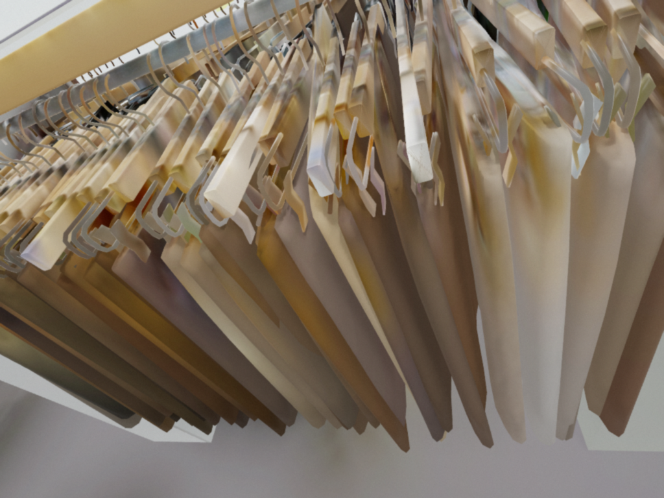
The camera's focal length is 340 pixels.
1. From this vantage point, how far off is pixel (417,216)? No need to be exact.
9 inches
2. Is pixel (259,102) more than 20 inches from where the picture was taken?
no
3. Camera distance of pixel (625,7)? No need to be exact.
7 inches
4. Give me the range from the camera to pixel (130,247). No need to be exact.
12 inches
5. Which sits further from the lens, pixel (640,146) or pixel (293,332)?
pixel (293,332)
